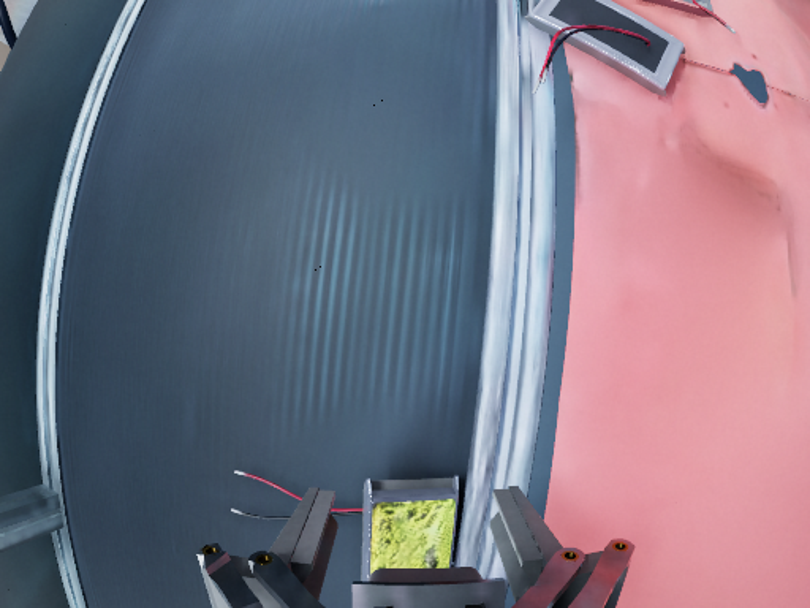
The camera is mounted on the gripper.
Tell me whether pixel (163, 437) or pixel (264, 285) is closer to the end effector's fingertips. Pixel (264, 285).
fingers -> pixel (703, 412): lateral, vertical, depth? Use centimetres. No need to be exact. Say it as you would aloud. Right nineteen centimetres, up two centimetres and forward three centimetres.
